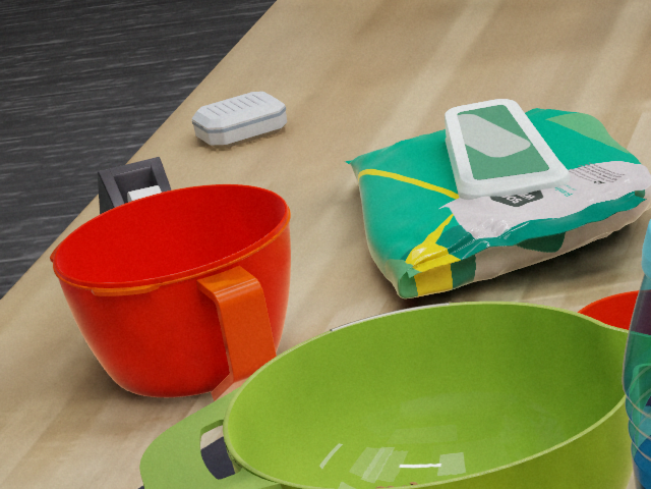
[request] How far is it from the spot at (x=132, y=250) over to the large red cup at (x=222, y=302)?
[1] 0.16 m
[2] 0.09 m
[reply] [1]
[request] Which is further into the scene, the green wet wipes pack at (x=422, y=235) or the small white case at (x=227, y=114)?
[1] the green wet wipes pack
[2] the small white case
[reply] [2]
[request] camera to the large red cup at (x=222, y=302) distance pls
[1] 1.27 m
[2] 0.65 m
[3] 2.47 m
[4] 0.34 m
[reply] [1]
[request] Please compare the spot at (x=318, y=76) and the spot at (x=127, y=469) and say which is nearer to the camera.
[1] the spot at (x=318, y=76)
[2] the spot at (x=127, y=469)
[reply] [2]
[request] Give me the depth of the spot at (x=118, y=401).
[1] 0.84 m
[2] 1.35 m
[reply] [2]
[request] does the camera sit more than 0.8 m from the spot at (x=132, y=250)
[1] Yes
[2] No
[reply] [1]
